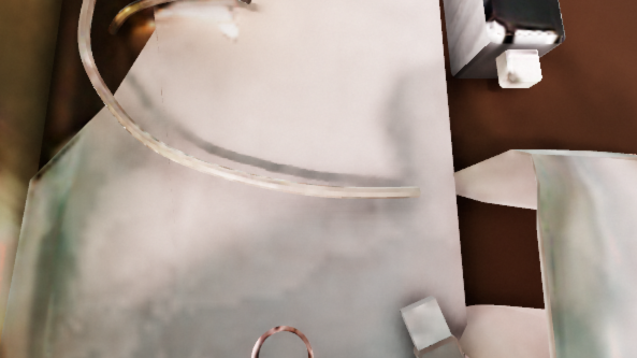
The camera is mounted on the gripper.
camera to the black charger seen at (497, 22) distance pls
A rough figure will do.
11 cm.
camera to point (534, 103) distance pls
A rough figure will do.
14 cm.
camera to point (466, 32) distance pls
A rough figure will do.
12 cm.
